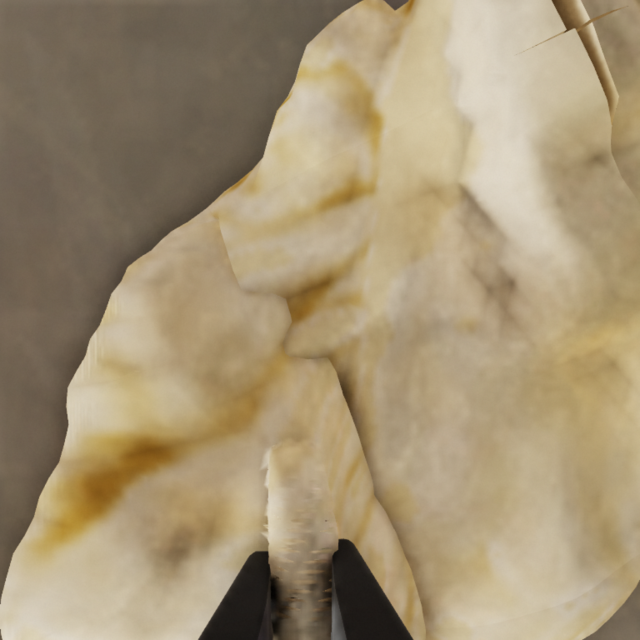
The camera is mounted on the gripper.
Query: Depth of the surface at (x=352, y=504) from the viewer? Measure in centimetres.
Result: The surface at (x=352, y=504) is at a depth of 13.5 cm.
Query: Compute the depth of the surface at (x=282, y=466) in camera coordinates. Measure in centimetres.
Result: From the viewpoint of this photo, the surface at (x=282, y=466) is 11.0 cm away.
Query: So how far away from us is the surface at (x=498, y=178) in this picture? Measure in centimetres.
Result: The surface at (x=498, y=178) appears at a camera distance of 12.6 cm.
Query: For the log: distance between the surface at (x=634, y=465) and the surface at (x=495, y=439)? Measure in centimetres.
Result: The distance from the surface at (x=634, y=465) to the surface at (x=495, y=439) is 2.8 cm.
